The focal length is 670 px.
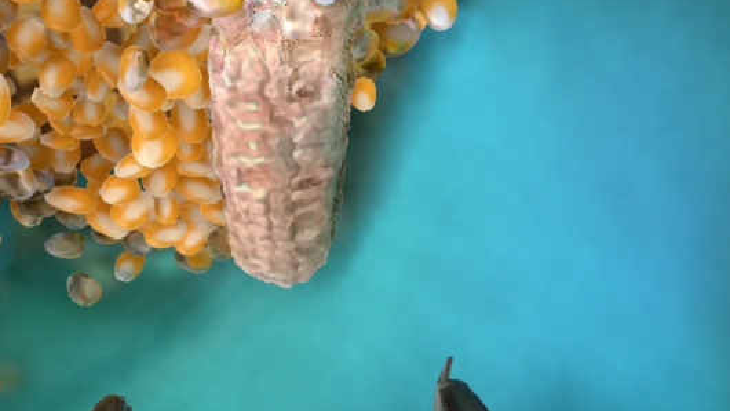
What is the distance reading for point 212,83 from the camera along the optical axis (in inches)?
5.50

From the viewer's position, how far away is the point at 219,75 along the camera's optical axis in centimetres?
13.7

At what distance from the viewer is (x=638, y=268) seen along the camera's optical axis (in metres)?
0.12

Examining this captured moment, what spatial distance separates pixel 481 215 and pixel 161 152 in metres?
0.07

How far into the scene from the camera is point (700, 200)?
0.12 m

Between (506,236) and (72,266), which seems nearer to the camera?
(506,236)

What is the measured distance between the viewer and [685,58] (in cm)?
11.7

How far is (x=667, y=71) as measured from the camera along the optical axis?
12.0 centimetres

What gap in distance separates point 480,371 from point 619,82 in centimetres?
6.6

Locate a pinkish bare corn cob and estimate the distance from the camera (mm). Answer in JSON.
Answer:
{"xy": [270, 188], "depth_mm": 148}

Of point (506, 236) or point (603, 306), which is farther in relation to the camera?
point (506, 236)

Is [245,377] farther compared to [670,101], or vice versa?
[245,377]

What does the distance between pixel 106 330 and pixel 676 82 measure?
0.16 metres

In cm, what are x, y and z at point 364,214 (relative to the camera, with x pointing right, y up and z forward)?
(0.0, -0.2, 18.5)

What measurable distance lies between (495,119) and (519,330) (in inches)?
1.88

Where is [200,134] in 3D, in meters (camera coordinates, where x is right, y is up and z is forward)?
(-0.039, 0.017, 0.154)

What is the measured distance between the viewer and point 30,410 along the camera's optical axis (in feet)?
0.64

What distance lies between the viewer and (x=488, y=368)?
14.5cm
